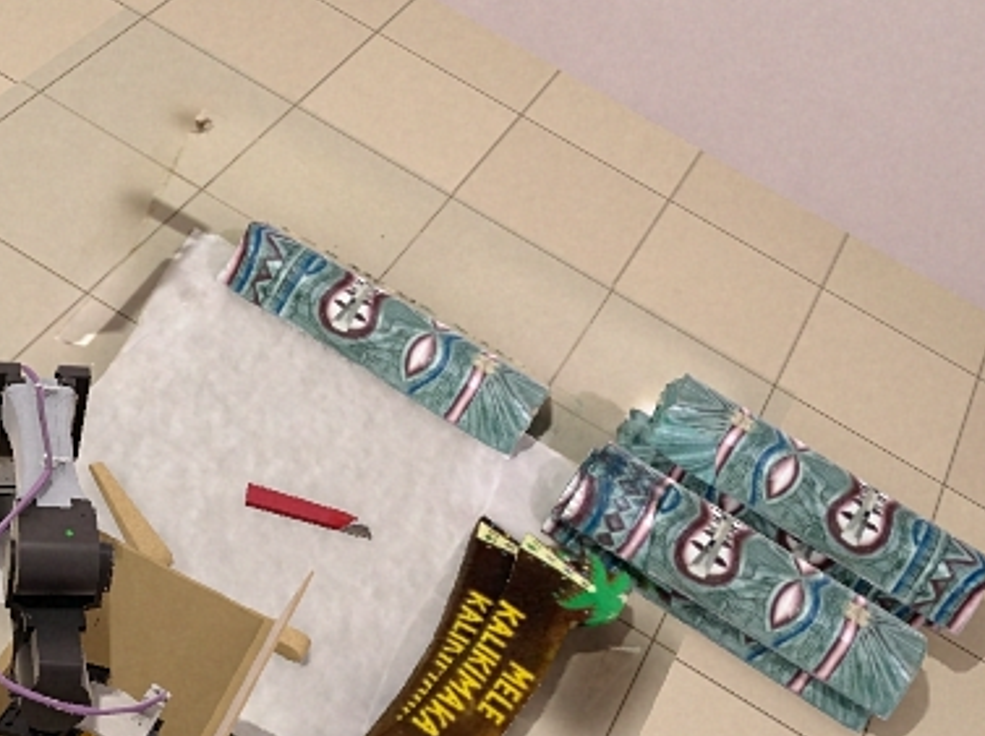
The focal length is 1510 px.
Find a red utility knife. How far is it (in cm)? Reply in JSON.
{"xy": [288, 507], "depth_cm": 194.9}
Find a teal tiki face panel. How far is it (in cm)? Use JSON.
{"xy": [735, 575], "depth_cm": 199.0}
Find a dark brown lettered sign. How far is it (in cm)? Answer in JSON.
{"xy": [476, 700], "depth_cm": 179.8}
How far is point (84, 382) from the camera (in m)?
1.425
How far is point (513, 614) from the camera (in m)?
1.888
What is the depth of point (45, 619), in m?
1.248
